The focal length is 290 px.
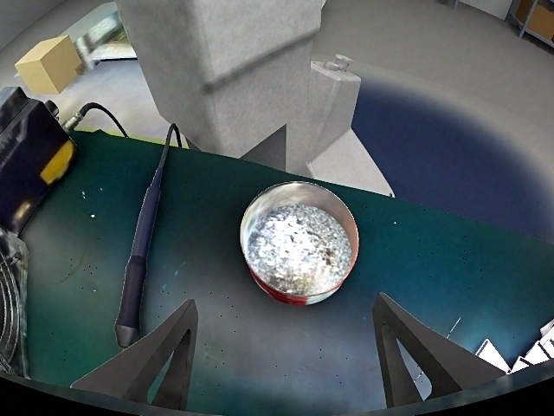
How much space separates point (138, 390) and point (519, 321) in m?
0.300

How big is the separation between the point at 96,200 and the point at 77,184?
1.78 inches

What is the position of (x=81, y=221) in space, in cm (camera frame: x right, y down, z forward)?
(-20.3, 1.4, 24.9)

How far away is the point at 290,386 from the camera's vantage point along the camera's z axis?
0.179 meters

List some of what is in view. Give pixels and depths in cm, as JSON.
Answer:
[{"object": "soldering iron", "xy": [132, 285], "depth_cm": 20.0}, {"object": "black cord", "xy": [90, 107], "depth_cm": 29.5}]

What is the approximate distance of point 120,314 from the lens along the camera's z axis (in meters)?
0.186

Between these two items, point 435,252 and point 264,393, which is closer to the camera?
point 264,393

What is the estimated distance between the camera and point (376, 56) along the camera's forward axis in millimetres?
1673

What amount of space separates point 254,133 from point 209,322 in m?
0.216

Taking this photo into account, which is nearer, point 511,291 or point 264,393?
point 264,393

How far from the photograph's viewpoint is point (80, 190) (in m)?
0.269

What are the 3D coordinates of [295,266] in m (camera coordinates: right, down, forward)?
(0.014, 0.044, 0.213)

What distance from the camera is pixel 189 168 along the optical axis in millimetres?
277

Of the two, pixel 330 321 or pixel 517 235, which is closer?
pixel 330 321

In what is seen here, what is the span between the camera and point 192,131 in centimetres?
32.1

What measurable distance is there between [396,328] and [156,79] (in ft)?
1.115

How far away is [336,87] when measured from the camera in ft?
1.603

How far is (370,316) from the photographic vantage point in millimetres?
202
